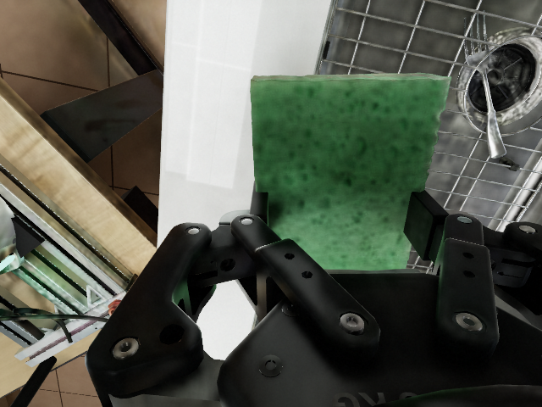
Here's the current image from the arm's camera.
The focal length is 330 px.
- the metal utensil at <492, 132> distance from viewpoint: 43 cm.
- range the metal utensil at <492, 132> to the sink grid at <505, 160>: 6 cm.
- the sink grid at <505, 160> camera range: 47 cm.
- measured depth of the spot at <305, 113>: 13 cm.
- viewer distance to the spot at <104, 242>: 50 cm.
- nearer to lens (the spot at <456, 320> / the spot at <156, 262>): The spot at <456, 320>.
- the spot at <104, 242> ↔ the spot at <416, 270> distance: 51 cm.
